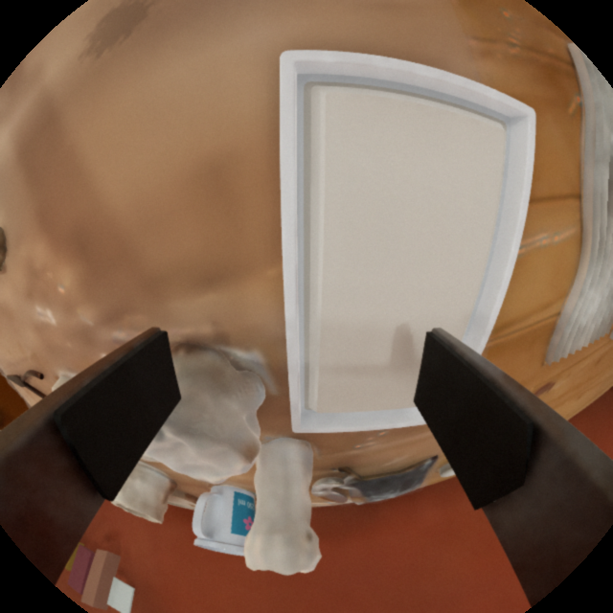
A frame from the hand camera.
<question>Measure how far the spot at (x=334, y=428) sits above or below the gripper's centerline in the wrist view. Give it in mm. Just the number. Use signs: + is up.</question>
<answer>-75</answer>
<question>Please estimate the fingertips' distance from the dark pliers. Give it in mm. Just the number.</question>
<answer>312</answer>
<question>How far in front of the tool tip does the white rectangular tray at (x=360, y=285) sit along the approach axis, ignoring sideways offset (mm)? Just the number.</question>
<answer>33</answer>
<question>how far is the hand from the off-white hourglass-shaped vase at (x=285, y=497) at the finger tips
Give it in mm. Just the number.</question>
<answer>138</answer>
